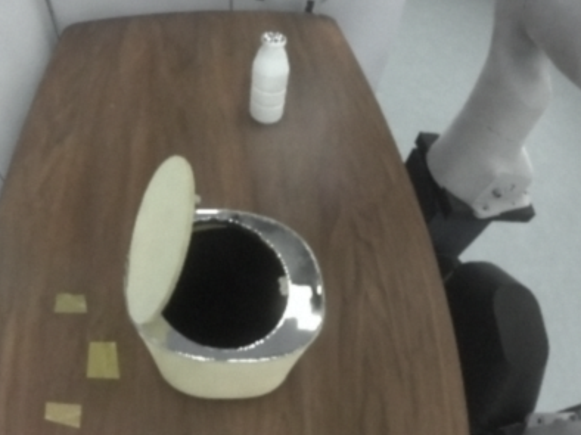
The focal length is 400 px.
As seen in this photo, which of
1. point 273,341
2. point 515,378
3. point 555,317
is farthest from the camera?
point 555,317

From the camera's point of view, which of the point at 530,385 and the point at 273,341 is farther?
the point at 530,385

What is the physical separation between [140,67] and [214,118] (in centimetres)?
19.5

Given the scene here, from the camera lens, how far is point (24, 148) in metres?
0.50

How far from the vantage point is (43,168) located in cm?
48.6

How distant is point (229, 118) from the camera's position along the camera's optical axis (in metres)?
0.59

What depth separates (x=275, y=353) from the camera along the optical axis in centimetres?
26.2

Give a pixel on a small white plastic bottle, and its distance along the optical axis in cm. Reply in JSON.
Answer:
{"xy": [273, 96], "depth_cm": 54.5}

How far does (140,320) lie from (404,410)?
32.2 cm

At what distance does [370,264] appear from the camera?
0.48m

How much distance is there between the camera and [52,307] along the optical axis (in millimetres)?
381

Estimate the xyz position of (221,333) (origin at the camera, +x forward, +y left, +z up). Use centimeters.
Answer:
(39.9, 6.9, -12.1)

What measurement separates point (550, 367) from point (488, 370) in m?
1.16

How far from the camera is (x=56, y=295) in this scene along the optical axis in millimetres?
390

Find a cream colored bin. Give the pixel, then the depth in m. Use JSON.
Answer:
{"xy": [146, 280], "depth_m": 0.209}

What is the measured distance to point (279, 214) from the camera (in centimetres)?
50.2

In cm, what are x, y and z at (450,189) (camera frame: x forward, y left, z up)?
(63.5, -26.8, 5.1)

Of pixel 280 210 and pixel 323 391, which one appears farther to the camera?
pixel 280 210

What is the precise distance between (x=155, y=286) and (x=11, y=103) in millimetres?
622
